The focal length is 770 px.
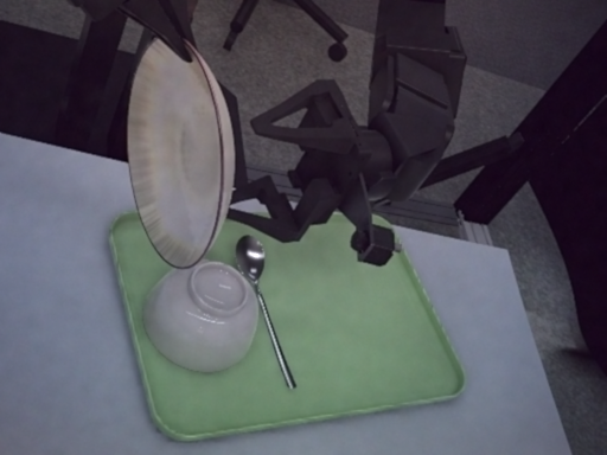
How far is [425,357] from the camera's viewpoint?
888mm

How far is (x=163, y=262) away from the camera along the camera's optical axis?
81.5 cm

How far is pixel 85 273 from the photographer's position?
30.25 inches

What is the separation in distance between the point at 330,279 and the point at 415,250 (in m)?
0.156

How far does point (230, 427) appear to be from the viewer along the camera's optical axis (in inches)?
28.52

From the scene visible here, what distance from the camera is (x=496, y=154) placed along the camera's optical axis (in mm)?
1966

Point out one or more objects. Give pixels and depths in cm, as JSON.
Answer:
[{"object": "bowl", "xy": [209, 300], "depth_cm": 73.1}, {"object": "metal spoon", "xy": [248, 256], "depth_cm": 86.3}, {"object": "beige plate", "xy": [189, 164], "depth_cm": 63.2}]

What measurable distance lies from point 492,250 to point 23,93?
0.904m

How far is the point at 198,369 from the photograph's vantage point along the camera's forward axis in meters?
0.744

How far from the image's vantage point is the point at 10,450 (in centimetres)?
62.8

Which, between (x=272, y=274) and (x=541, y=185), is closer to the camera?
(x=272, y=274)

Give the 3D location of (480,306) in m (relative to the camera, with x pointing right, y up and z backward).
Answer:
(0.229, -0.102, -0.989)

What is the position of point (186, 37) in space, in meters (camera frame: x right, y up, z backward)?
(-0.085, 0.138, -0.556)

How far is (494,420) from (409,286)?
7.38 inches

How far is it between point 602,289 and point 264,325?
132.8 cm

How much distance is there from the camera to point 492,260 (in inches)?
41.61

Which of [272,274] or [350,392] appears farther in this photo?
[272,274]

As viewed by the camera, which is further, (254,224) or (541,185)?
(541,185)
